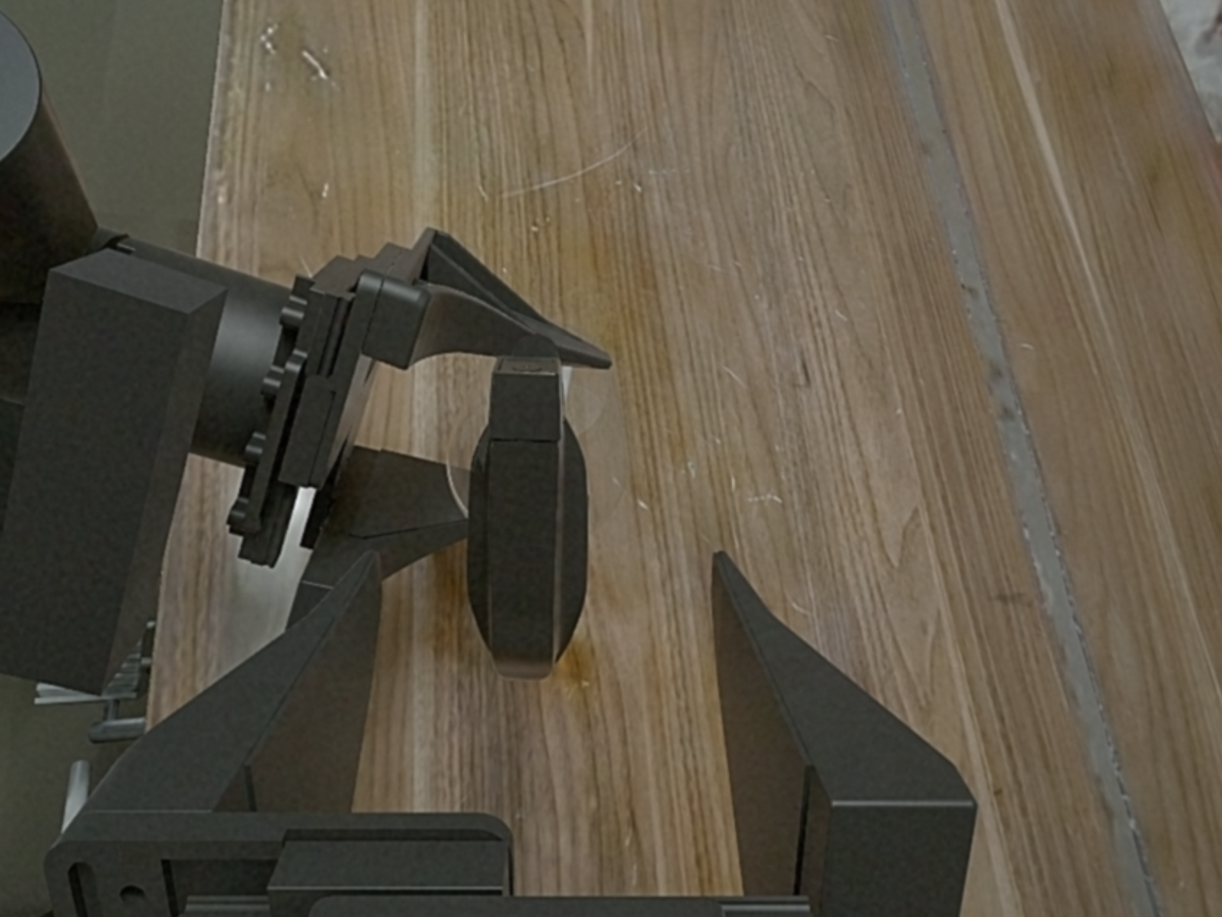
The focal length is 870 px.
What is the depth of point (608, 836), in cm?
38.5
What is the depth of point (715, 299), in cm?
50.6
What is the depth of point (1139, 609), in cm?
50.7
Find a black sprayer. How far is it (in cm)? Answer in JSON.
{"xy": [515, 581], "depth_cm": 19.9}
